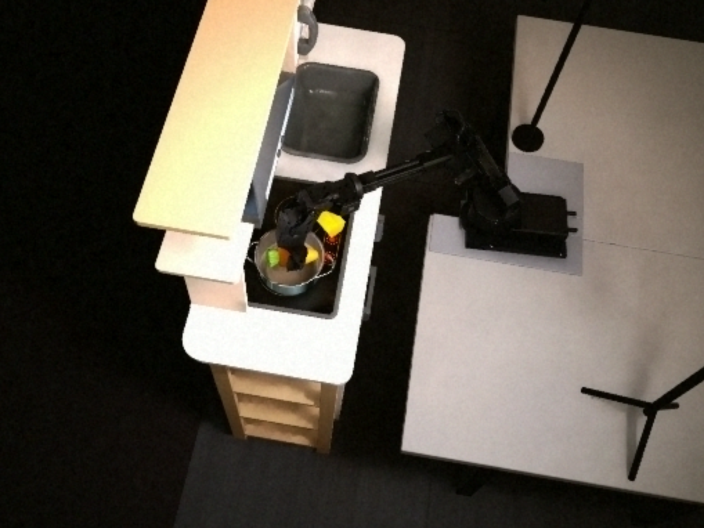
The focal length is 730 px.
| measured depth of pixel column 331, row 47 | 156 centimetres |
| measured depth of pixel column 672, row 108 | 170 centimetres |
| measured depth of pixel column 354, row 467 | 170 centimetres |
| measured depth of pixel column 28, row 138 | 207 centimetres |
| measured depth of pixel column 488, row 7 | 243 centimetres |
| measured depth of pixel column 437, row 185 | 209 centimetres |
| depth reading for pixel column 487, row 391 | 136 centimetres |
